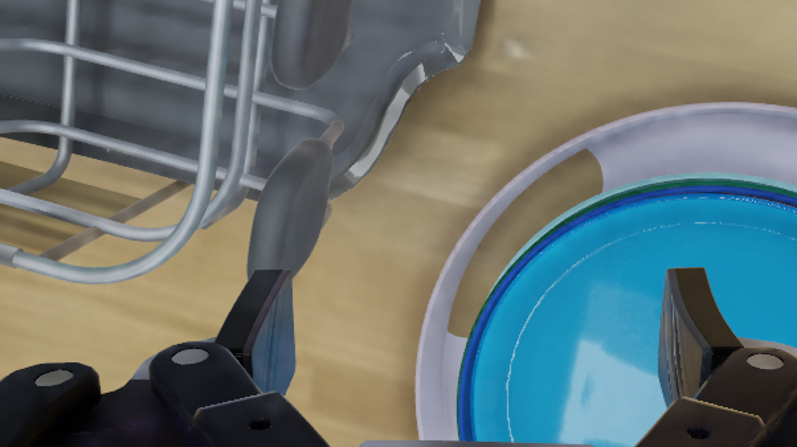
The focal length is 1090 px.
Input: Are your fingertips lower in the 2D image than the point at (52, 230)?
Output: Yes.
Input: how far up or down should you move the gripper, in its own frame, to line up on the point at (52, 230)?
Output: Move 3.9 centimeters down.
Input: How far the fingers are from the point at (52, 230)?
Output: About 21.3 centimeters straight-line.
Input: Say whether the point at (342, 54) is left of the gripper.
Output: Yes
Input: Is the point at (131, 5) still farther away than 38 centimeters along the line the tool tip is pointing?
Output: No
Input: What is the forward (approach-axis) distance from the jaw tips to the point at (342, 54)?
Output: 19.9 centimeters.
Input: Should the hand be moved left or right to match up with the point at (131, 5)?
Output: Looks like left.
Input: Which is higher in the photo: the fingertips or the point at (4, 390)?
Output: The fingertips are higher in the photo.
